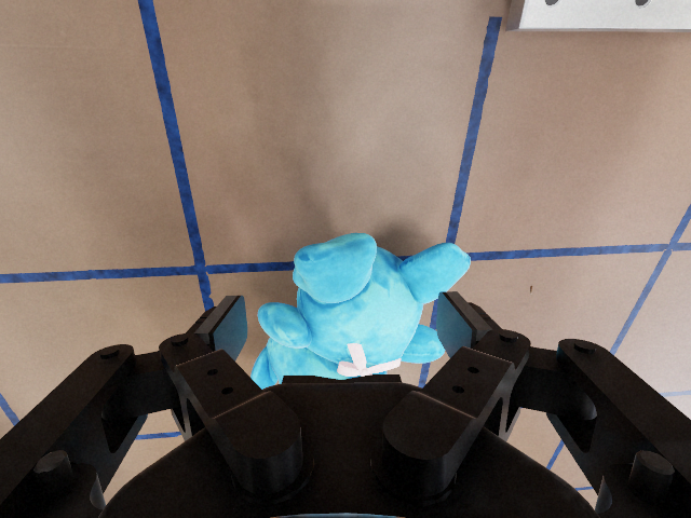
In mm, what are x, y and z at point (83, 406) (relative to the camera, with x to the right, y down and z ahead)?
(-61, 34, 74)

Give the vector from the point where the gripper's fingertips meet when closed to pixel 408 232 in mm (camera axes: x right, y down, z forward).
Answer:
(62, -48, 165)

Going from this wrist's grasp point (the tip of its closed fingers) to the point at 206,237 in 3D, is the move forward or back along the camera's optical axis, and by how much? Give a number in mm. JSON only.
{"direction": "forward", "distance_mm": 140}

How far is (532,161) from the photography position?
302mm

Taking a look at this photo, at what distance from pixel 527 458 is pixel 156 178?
11.58 inches

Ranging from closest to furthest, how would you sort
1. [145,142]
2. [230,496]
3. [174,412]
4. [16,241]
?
[230,496] < [174,412] < [145,142] < [16,241]

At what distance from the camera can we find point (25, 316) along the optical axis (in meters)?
0.31

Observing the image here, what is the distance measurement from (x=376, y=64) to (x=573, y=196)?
0.22 metres

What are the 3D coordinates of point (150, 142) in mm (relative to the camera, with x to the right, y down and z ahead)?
(-152, -91, 251)

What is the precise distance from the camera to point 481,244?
0.34 meters

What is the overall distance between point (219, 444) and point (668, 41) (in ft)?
1.31

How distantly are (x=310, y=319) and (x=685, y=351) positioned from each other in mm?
519

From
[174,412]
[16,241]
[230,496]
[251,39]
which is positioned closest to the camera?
[230,496]

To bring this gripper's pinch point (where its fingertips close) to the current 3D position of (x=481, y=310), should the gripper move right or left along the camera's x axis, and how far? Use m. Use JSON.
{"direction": "right", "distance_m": 0.056}

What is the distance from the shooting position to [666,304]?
0.41 meters

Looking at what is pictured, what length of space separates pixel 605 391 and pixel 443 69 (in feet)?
0.81

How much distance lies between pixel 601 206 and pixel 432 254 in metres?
0.21

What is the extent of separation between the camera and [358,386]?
0.08 m

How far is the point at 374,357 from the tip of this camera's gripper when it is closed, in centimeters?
12.3

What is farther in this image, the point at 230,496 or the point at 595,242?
the point at 595,242

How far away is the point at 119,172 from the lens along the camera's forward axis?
0.844 ft

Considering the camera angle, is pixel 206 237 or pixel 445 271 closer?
pixel 445 271

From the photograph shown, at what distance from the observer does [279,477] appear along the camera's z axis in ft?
0.18

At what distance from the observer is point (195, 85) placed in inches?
9.34

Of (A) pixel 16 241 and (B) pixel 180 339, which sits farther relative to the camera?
(A) pixel 16 241

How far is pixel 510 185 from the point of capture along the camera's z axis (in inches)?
12.19

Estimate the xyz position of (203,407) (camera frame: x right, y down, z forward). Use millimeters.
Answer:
(-29, 30, 67)
